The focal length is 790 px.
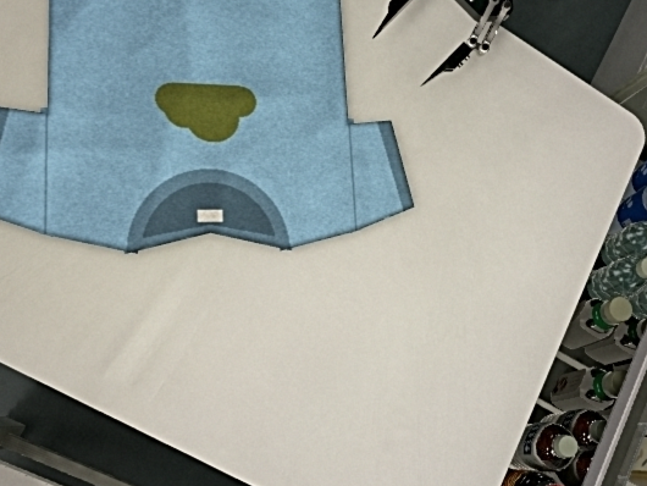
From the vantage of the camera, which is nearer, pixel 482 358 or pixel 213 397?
pixel 213 397

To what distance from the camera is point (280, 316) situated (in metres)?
0.797

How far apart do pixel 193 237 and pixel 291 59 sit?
0.218 meters

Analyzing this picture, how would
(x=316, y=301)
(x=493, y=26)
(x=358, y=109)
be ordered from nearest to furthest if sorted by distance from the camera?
1. (x=493, y=26)
2. (x=316, y=301)
3. (x=358, y=109)

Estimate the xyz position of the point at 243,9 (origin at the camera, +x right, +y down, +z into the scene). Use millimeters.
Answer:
(-82, -247, 852)

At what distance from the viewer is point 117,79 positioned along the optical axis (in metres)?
0.810

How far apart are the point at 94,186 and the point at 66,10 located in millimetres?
180

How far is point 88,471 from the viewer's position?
127.5cm

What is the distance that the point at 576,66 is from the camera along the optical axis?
5.935 feet

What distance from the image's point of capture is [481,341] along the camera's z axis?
0.832m

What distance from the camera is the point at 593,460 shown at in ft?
3.016

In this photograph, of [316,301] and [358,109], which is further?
[358,109]

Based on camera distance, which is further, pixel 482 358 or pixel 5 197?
pixel 482 358

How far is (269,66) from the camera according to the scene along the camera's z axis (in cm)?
84.4

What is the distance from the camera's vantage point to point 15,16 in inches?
31.87

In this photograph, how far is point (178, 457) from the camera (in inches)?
57.85

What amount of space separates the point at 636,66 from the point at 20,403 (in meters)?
1.292

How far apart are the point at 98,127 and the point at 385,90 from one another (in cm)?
29.7

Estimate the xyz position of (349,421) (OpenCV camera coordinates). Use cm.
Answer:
(2.8, 17.8, 78.9)

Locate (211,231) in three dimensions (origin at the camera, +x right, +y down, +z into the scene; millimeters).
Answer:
(-107, -11, 797)

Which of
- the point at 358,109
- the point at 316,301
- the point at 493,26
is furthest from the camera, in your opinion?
the point at 358,109

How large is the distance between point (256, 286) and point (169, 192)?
0.125 meters

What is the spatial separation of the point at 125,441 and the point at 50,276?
2.524ft
